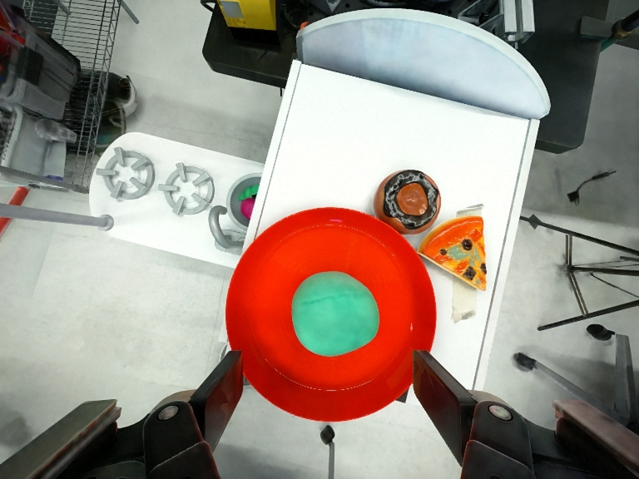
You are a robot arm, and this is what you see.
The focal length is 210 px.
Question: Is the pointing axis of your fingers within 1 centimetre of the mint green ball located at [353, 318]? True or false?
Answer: False.

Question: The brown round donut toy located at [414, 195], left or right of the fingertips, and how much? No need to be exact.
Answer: Looks like 8 centimetres to the right.

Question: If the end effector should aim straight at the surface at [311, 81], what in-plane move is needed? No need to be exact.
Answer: About 1 centimetre to the left and 23 centimetres up.

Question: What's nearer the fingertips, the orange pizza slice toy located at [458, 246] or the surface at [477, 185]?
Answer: The orange pizza slice toy located at [458, 246], it's closer.

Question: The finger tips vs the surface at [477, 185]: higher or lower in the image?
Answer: In the image, the finger tips appear lower than the surface at [477, 185].

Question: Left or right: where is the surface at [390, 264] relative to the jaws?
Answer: Pretty sure it's right.

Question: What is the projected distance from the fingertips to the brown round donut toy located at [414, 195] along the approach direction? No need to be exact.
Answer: About 7 centimetres, forward only.

